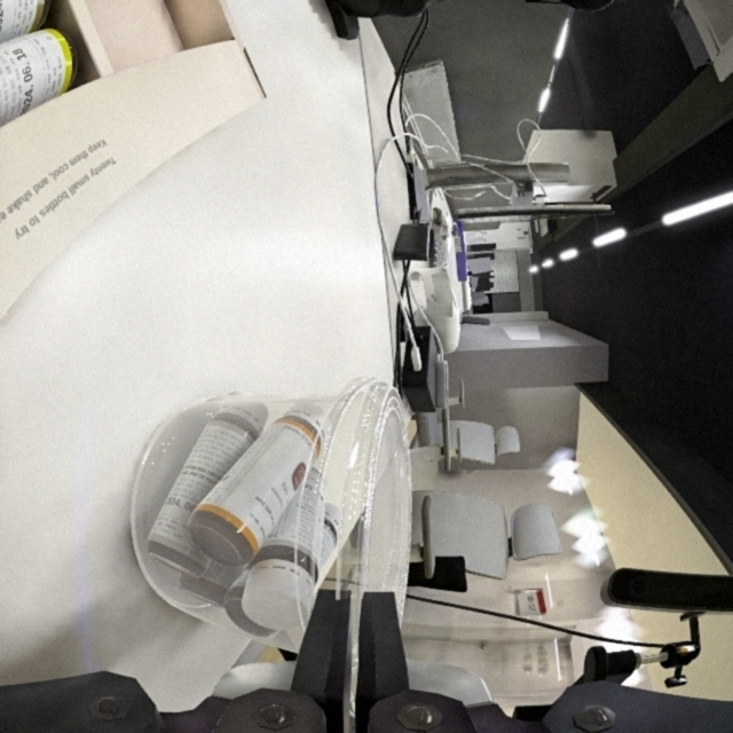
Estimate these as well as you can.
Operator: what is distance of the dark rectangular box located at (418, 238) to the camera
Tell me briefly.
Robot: Looks like 55.7 cm.
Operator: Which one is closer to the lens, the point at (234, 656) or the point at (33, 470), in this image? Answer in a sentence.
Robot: The point at (33, 470) is nearer the lens.
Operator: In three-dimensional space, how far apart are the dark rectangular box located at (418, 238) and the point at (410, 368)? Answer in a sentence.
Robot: The distance is about 20.0 cm.
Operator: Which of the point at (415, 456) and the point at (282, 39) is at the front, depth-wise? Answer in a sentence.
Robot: The point at (282, 39) is closest.
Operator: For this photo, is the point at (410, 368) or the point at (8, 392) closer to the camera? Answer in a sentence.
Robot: The point at (8, 392) sits closer.
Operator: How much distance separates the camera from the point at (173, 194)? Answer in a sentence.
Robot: It's roughly 13.4 cm from the lens.
